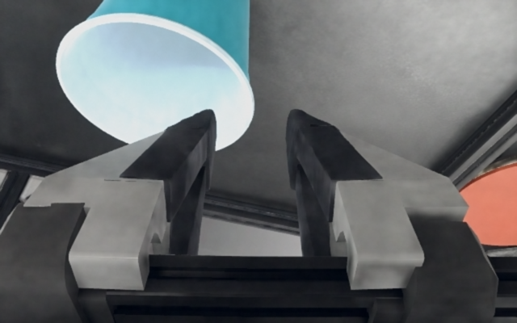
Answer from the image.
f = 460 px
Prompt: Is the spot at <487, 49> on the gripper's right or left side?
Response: right

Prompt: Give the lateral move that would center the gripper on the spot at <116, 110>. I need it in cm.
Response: left 7.6

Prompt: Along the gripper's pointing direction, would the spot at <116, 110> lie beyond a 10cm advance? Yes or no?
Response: no

